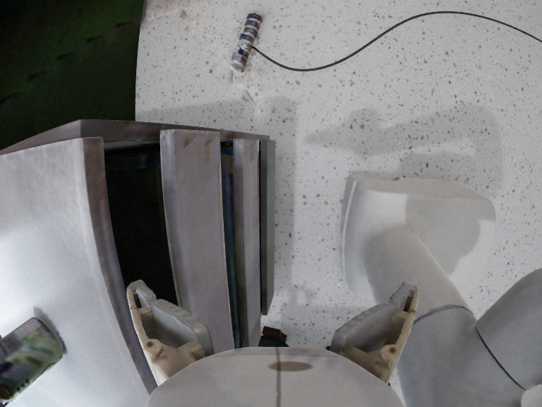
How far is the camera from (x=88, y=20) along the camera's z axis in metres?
0.628

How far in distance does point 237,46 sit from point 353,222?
2.512 feet

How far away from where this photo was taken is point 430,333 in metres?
0.275

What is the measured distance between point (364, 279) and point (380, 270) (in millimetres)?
235

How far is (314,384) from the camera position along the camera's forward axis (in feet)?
0.207

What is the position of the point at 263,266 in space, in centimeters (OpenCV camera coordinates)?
(-2.4, 20.2, 80.7)

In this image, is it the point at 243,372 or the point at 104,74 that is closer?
the point at 243,372

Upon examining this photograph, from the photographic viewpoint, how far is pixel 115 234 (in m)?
0.441

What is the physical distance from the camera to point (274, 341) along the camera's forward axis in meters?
1.074

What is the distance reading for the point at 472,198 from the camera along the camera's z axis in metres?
0.596

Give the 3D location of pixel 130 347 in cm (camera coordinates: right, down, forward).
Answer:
(-12.3, 12.7, 17.8)

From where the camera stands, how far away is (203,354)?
105 mm

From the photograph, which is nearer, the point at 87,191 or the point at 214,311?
the point at 87,191

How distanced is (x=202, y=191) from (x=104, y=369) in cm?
25.2

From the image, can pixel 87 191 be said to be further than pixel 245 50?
No

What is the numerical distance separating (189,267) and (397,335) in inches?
9.64

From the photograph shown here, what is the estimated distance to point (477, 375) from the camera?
0.170 meters
